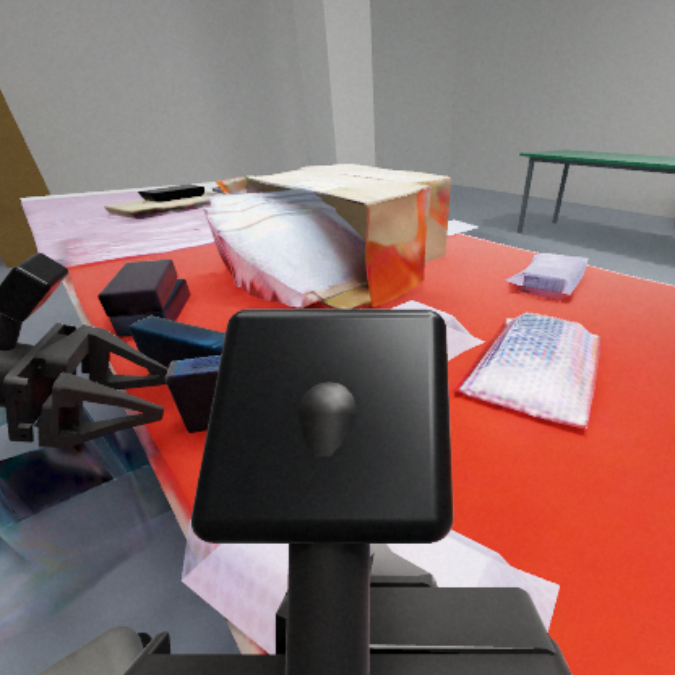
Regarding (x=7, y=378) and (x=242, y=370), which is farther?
(x=7, y=378)

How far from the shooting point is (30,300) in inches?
13.48

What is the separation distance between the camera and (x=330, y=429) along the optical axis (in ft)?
0.20

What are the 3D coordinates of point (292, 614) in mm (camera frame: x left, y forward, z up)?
(7, 58, -44)

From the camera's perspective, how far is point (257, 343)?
0.07 metres

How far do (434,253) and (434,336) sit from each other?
872 millimetres

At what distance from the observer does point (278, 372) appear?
6.9 cm

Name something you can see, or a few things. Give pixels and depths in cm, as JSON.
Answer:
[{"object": "open tan cardboard box", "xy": [404, 219], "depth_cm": 68.7}, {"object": "beige flat slab", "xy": [189, 205], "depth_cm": 148.3}, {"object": "black box", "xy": [137, 279], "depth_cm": 65.9}]

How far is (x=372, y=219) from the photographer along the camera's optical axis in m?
0.62

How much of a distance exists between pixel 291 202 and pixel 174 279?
265 mm

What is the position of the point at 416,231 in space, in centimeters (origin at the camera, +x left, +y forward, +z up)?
(-15.7, 71.8, 19.1)

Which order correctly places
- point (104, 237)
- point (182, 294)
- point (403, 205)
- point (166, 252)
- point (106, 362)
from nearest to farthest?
point (106, 362), point (403, 205), point (182, 294), point (166, 252), point (104, 237)

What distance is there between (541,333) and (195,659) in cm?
51.3

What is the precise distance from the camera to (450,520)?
0.175ft

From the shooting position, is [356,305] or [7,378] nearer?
[7,378]

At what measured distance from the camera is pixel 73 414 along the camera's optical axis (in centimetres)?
36.5

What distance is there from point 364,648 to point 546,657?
0.159 feet

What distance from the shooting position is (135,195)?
1.81 meters
